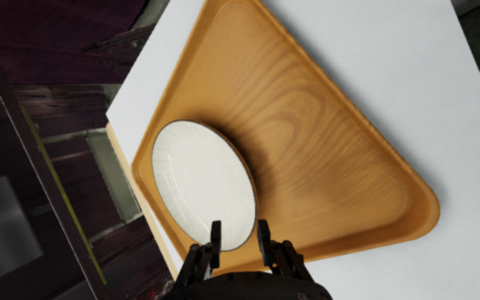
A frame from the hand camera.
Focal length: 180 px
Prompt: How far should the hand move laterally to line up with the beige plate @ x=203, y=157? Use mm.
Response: Just about 42 mm left.

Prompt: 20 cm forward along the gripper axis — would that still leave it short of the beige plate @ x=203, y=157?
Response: No.

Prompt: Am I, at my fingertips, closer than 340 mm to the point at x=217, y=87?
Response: Yes.

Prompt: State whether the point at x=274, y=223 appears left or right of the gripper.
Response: Going by the photo, right.

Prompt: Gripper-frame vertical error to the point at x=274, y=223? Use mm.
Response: It's 29 mm down.

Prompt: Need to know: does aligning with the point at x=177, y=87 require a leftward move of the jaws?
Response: Yes.

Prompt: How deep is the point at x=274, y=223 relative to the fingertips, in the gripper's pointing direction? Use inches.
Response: Still 1.7 in.

